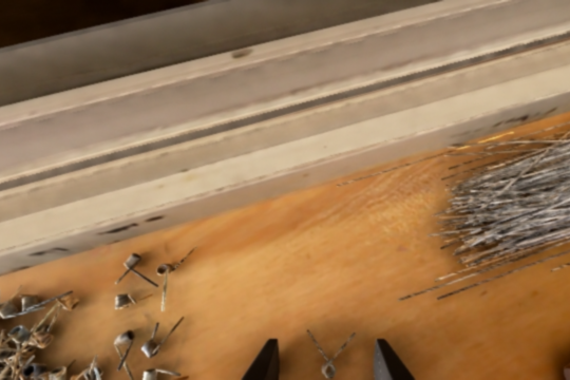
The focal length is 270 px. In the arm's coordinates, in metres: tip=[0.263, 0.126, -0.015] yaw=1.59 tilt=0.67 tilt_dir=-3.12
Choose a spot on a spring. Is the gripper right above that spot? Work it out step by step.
Spring: pixel (27, 303)
Spot straight below the gripper: (326, 348)
Error right in the image ≈ -0.108 m
Error up in the image ≈ 0.015 m
Image right, in the arm's axes = (cos(yaw), sin(yaw)) = (cos(1.59), sin(1.59)) = (-0.019, 1.000)
Image up, in the arm's axes = (-sin(yaw), cos(yaw)) = (-1.000, -0.019)
Move = error right × image right + error up × image up = -0.108 × (-0.019, 1.000) + 0.015 × (-1.000, -0.019) = (-0.013, -0.108) m
Target = tip + move = (0.263, 0.126) + (-0.013, -0.108) = (0.250, 0.018) m
Length of the move = √((-0.013)² + (-0.108)²) = 0.109 m
Lined up (within 0.02 m)? 0.109 ≥ 0.02, so no
